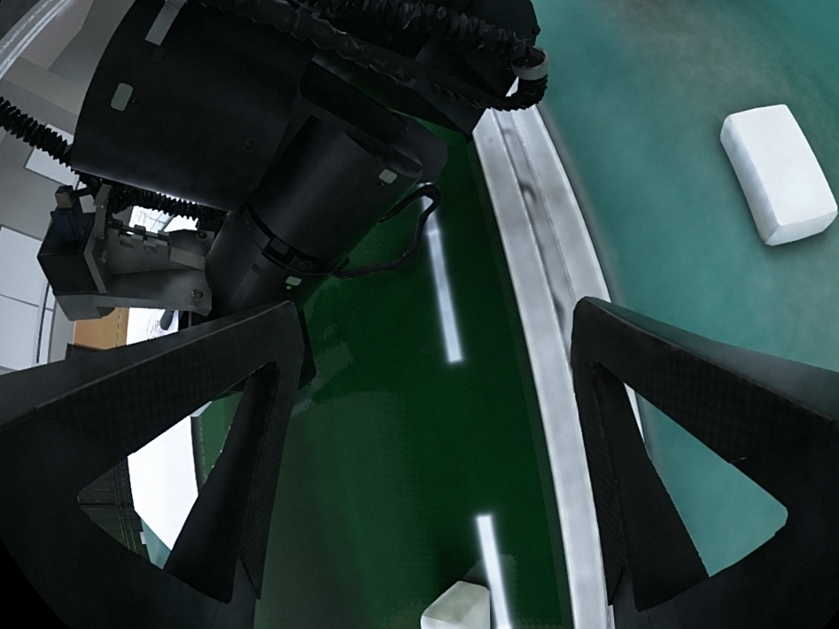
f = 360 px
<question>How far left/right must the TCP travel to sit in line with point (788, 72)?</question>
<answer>right 185 millimetres</answer>
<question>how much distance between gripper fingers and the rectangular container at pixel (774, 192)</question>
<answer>137 millimetres</answer>
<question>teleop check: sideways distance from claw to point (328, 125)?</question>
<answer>left 36 millimetres</answer>
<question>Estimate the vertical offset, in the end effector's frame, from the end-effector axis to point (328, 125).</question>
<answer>up 38 millimetres</answer>
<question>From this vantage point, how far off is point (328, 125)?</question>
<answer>106 millimetres</answer>
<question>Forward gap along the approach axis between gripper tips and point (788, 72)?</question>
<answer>81 millimetres</answer>
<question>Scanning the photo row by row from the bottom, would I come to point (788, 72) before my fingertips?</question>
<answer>no</answer>
